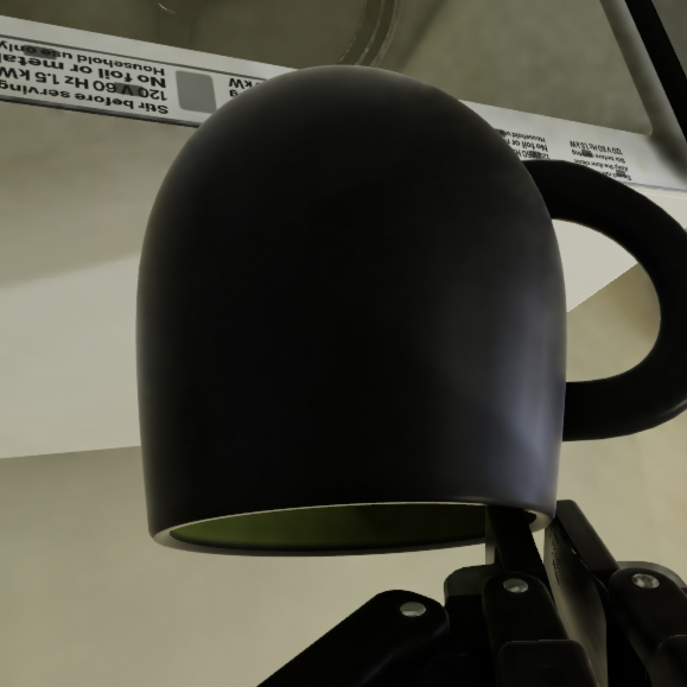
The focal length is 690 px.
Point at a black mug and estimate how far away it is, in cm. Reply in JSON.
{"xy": [382, 240], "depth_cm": 12.8}
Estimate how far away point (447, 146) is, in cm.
14.2
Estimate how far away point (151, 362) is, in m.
0.14
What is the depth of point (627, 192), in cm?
17.7
